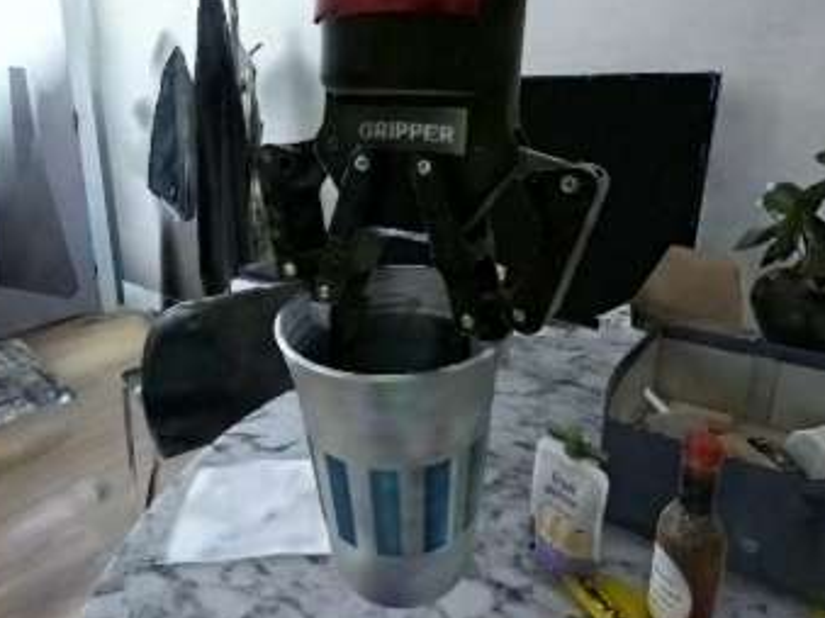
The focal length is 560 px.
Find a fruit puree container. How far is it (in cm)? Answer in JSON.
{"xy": [573, 482], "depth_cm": 50.6}
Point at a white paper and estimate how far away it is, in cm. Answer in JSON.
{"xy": [212, 521], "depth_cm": 57.6}
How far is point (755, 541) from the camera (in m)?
0.498
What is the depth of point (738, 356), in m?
0.753
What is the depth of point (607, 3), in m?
1.404
